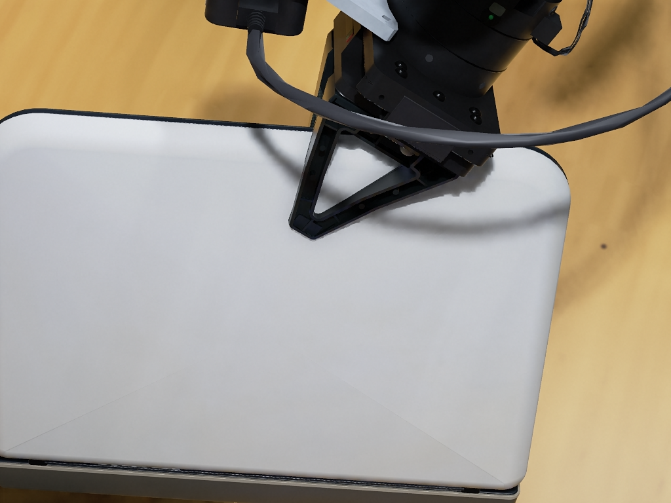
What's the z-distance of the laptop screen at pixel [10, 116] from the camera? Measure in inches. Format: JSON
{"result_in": 33.8}
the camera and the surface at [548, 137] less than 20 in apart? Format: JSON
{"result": false}
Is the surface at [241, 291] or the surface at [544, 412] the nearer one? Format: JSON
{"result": "surface at [241, 291]"}
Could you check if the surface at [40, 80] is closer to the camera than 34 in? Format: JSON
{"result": false}
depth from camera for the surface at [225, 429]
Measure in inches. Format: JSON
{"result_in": 37.1}
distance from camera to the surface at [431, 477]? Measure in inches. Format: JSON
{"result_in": 37.7}
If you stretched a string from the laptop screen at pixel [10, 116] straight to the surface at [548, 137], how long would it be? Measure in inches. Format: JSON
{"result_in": 10.4}
